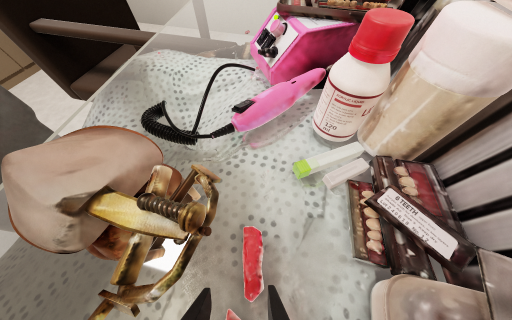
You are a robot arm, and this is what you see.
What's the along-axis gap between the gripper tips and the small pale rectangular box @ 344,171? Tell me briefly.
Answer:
0.071 m or so.
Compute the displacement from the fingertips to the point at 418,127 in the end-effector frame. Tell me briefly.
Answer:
About 0.128 m right, 0.085 m up and 0.058 m forward.
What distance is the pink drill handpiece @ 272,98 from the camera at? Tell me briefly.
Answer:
The depth is 0.175 m.
